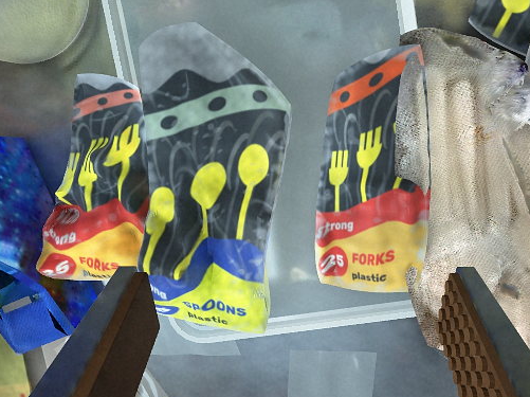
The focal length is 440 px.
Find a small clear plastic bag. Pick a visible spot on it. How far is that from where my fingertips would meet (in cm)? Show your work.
Where the fingertips would meet: pixel (297, 269), depth ~ 12.8 cm
Small clear plastic bag: pixel (346, 379), depth ~ 32.5 cm
Ahead = object depth - fingertip depth = 32.5 - 12.8 = 19.7 cm
Right of the fingertips ~ 3.5 cm
Down from the fingertips ~ 10.4 cm
Distance = sqrt(ahead**2 + right**2 + down**2) = sqrt(19.7**2 + 3.5**2 + 10.4**2) = 22.5 cm
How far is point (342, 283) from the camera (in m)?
0.30
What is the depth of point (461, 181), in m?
0.28
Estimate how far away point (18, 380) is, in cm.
35.3
